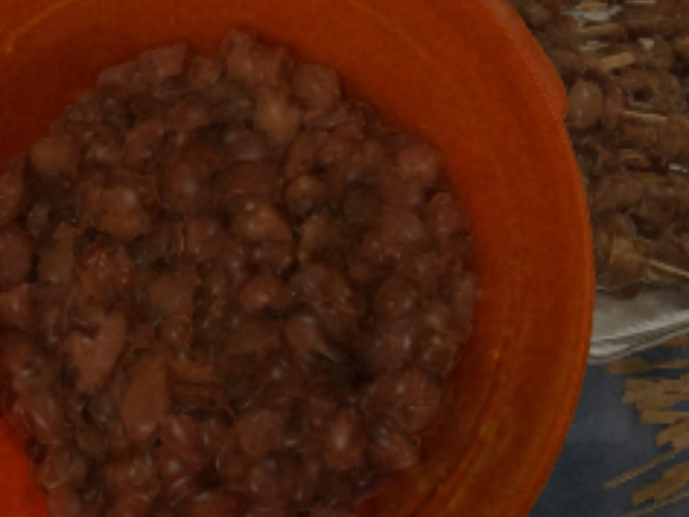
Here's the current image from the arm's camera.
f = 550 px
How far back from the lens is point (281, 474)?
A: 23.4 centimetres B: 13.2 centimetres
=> A: 23.4 centimetres
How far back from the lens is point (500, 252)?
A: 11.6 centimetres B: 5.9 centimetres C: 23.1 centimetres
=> C: 23.1 centimetres
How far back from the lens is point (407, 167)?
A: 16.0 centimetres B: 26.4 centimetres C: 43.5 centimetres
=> B: 26.4 centimetres
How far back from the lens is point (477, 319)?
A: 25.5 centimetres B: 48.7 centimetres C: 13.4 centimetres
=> A: 25.5 centimetres
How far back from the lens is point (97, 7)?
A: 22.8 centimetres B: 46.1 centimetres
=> A: 22.8 centimetres
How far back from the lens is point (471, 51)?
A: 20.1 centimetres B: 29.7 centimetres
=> A: 20.1 centimetres
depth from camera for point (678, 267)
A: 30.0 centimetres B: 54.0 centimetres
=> A: 30.0 centimetres
